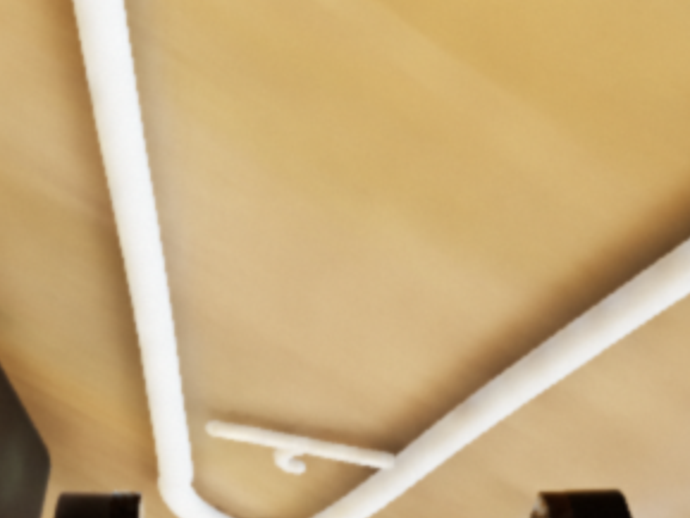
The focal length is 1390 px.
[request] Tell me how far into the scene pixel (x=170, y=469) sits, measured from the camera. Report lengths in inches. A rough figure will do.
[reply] 13 inches
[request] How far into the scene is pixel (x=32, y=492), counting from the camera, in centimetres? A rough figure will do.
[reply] 33 centimetres
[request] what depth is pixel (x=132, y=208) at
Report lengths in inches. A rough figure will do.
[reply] 10 inches
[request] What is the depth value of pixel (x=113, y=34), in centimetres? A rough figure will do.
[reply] 21 centimetres
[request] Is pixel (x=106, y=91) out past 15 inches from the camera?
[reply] No
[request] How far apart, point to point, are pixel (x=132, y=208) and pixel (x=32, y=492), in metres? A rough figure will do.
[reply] 0.11 metres
